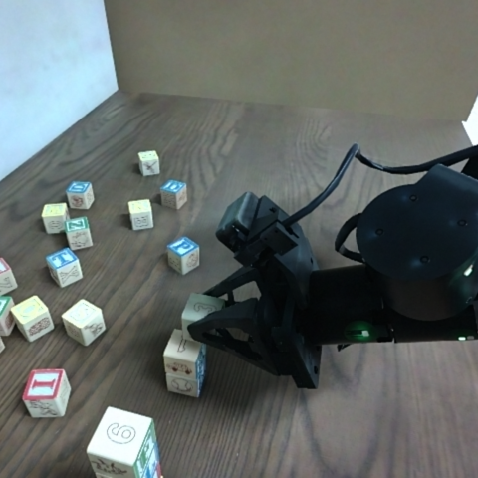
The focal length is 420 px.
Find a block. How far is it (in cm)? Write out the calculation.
Pixel: (33, 311)
Opposite edges: (23, 300), (41, 334)
Size in the image = sqrt((41 - 23)**2 + (334 - 300)**2) = 38 px
Physical size ~ 4.1 cm
Depth = focal length * physical size / size in the image = 420 * 4.1 / 38 = 45.3 cm
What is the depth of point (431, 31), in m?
0.825
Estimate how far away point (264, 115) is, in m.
0.946
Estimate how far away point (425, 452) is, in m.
0.363
